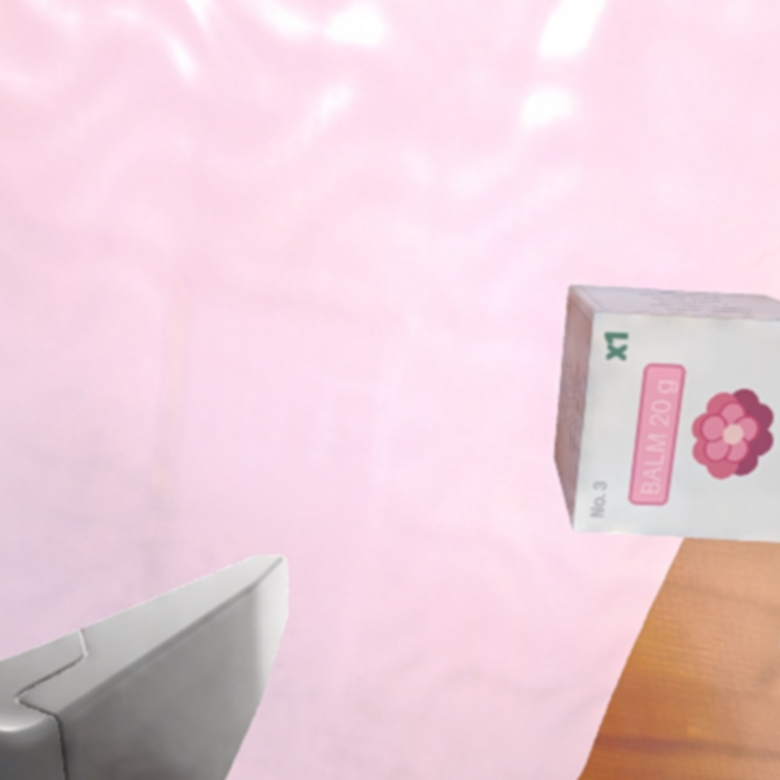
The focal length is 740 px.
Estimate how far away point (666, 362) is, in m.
0.13
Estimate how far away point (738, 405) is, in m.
0.14
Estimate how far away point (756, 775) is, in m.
0.21
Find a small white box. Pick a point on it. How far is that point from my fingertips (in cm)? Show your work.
Where the fingertips would meet: at (533, 606), depth ≈ 11.1 cm
Small white box: at (726, 372), depth ≈ 13.3 cm
Ahead = object depth − fingertip depth = 13.3 − 11.1 = 2.2 cm
Right of the fingertips ≈ 3.7 cm
Down from the fingertips ≈ -3.7 cm
Straight-line distance = √(ahead² + right² + down²) = √(2.2² + 3.7² + (-3.7)²) = 5.7 cm
